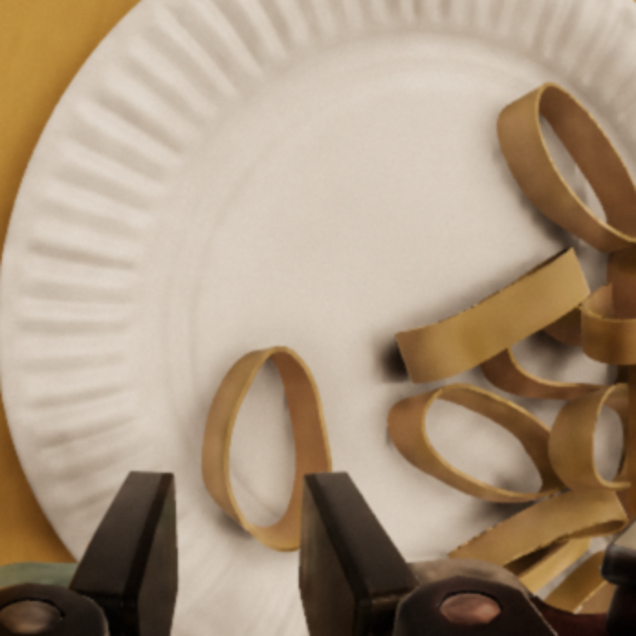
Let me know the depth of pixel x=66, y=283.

112 mm

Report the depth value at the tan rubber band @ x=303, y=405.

130 mm

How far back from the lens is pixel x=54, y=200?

107 mm

